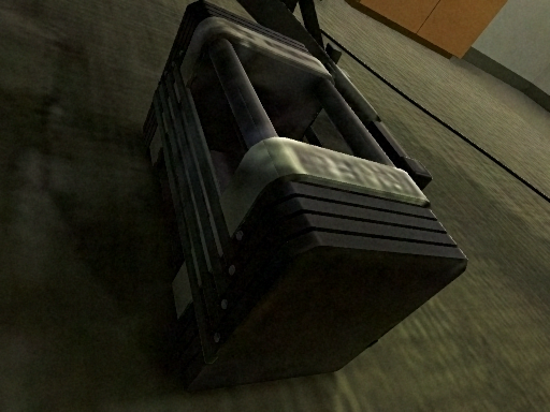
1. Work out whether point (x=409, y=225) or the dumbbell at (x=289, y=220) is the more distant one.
Point (x=409, y=225).
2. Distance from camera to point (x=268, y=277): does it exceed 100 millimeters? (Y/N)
Y.
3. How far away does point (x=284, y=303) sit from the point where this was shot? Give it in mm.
211 millimeters.
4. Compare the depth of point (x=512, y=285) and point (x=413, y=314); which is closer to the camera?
Point (x=413, y=314).
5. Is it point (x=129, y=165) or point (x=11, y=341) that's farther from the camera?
Point (x=129, y=165).
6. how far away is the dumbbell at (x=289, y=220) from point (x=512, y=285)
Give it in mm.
592 millimeters.
